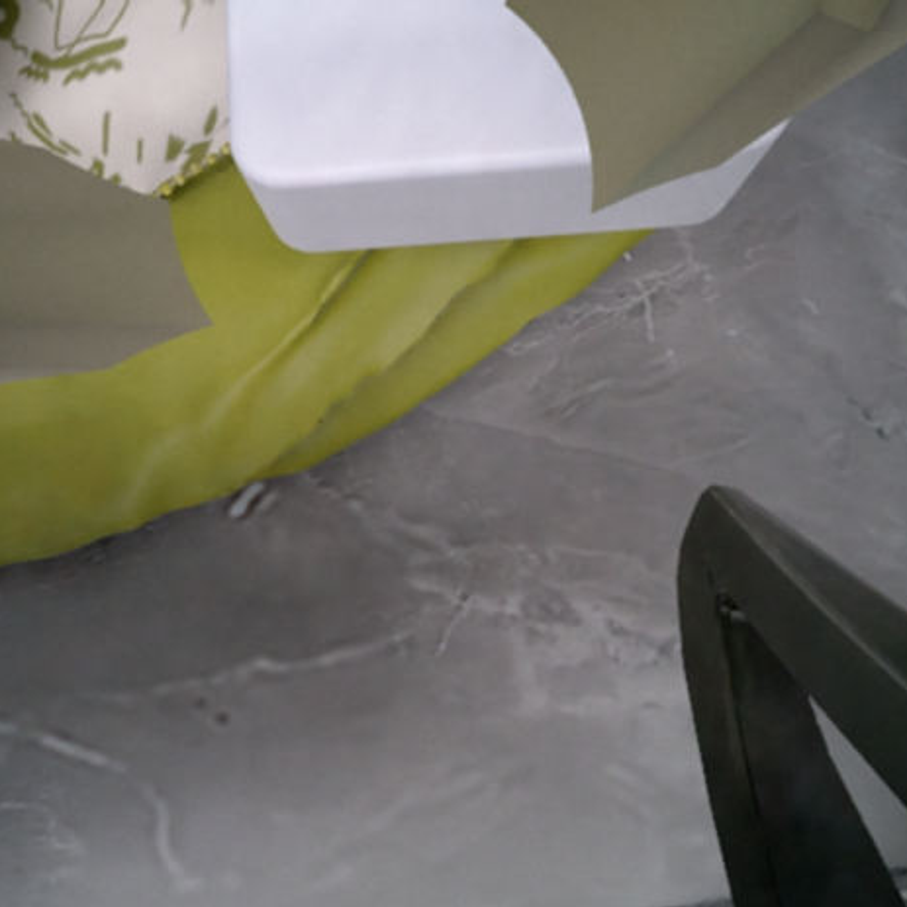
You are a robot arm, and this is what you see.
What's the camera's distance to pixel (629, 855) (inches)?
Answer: 9.1
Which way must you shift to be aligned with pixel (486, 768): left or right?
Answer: right
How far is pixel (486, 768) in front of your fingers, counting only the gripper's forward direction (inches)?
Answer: 2.0
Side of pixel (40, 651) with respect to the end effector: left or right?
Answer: left
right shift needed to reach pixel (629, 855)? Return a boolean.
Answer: true
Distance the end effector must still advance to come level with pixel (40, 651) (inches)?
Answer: 3.2
